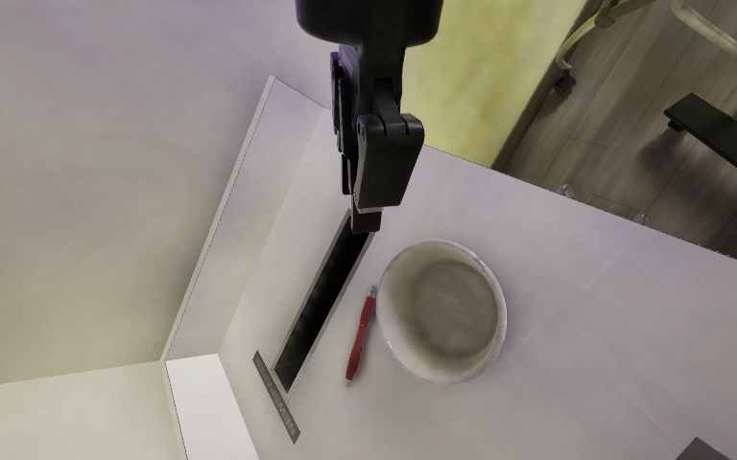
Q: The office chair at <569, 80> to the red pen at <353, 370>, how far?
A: Roughly 1182mm.
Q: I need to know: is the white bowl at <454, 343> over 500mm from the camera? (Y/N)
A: N.
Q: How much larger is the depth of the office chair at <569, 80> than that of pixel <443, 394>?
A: Roughly 698mm.
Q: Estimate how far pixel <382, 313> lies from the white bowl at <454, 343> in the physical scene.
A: Roughly 79mm.
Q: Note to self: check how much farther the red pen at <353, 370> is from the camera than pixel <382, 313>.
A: Roughly 73mm.
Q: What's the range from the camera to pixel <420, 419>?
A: Roughly 321mm.
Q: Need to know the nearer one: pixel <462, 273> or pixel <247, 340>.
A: Pixel <462, 273>.
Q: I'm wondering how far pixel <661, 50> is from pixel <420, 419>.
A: Roughly 1283mm.
